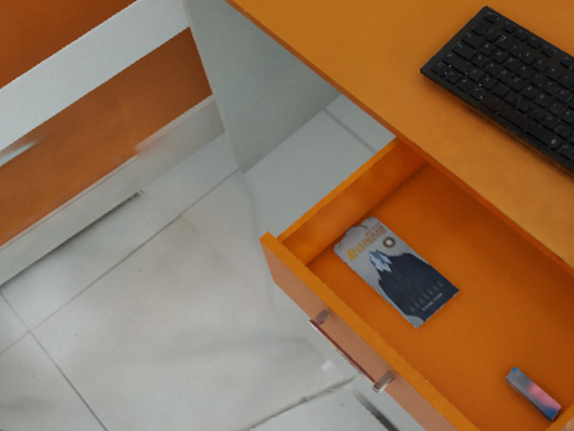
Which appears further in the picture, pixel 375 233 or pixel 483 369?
pixel 375 233

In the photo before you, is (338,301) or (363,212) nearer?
(338,301)

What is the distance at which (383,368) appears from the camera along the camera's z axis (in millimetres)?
1109

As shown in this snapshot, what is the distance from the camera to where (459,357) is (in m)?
1.18

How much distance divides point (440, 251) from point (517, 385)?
0.678ft

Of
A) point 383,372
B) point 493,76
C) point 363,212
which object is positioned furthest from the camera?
point 363,212

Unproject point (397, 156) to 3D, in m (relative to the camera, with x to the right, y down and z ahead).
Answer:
(0.142, -0.076, 1.257)

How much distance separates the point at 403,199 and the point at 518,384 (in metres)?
0.30

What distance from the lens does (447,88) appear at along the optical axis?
121.1cm

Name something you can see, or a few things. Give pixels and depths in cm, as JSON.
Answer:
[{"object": "small elongated container", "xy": [548, 409], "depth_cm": 111.9}, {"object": "screen protector package", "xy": [417, 291], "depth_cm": 122.9}, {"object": "black keyboard", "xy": [469, 65], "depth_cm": 121.6}]

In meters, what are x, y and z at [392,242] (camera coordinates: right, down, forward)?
(0.138, 0.035, 1.269)

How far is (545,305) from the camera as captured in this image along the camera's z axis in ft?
3.93

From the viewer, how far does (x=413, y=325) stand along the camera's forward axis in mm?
1206

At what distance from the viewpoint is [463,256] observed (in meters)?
1.25

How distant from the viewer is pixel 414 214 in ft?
4.23

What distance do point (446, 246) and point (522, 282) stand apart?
0.350 feet

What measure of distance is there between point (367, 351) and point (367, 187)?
0.777 ft

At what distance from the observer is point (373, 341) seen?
3.585 ft
